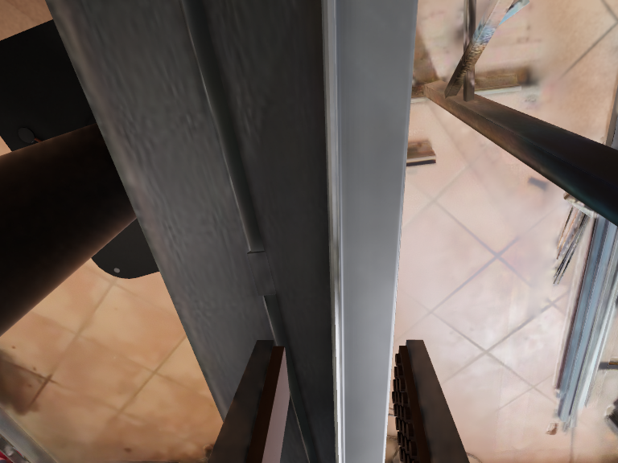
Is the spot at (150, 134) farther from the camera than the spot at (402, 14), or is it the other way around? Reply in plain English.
The spot at (150, 134) sits farther back.
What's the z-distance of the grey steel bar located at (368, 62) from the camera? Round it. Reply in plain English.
Depth: 9 centimeters.
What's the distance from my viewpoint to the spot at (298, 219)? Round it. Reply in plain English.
12 centimeters.
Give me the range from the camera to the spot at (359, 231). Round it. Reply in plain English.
It's about 11 centimeters away.
